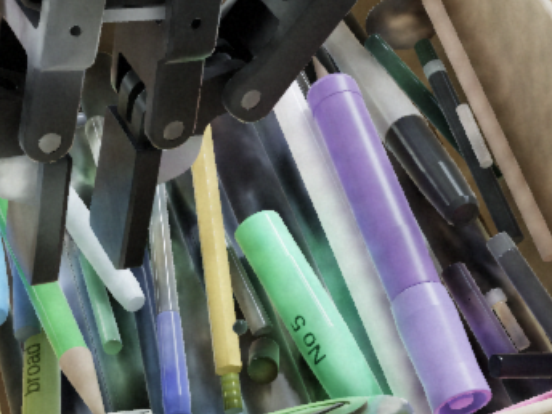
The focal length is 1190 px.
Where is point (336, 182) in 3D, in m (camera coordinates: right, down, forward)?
(0.019, -0.008, 0.377)

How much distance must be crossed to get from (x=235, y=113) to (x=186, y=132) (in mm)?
12

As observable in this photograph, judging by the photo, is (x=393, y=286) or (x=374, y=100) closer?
(x=393, y=286)

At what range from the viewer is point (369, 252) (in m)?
0.36

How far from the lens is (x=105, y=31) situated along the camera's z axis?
0.44 m

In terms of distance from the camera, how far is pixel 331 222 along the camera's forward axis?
0.37m

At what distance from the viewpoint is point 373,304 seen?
0.35m

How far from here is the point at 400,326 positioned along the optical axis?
13.41 inches

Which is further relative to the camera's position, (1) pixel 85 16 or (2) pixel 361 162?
(2) pixel 361 162

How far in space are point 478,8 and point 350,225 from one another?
0.09 meters

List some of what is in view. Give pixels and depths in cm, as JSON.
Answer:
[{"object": "purple marker", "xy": [408, 247], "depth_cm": 34.8}, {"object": "wooden pencil", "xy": [488, 119], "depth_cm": 39.3}, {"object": "yellow-green highlighter", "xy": [45, 395], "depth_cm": 31.7}]

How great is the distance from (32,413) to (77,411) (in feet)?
0.10

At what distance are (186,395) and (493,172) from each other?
133 mm

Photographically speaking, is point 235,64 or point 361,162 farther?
point 361,162

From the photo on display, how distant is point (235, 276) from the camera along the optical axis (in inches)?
14.37

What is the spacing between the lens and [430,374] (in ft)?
1.08

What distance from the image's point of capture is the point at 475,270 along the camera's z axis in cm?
37.7

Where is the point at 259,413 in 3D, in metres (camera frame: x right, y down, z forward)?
(-0.005, 0.060, 0.346)
